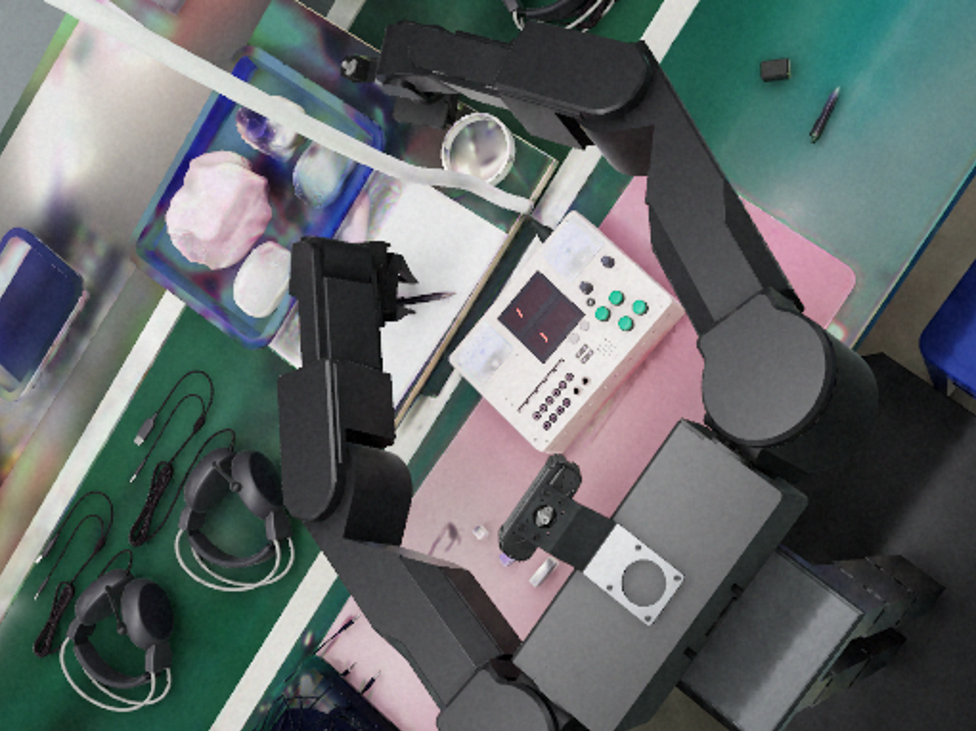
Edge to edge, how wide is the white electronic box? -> Around 0.25 meters.
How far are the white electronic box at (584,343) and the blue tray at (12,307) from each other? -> Around 0.95 meters.
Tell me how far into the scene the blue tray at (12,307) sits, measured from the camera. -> Around 2.01 meters.
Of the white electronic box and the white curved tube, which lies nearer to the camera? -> The white curved tube.
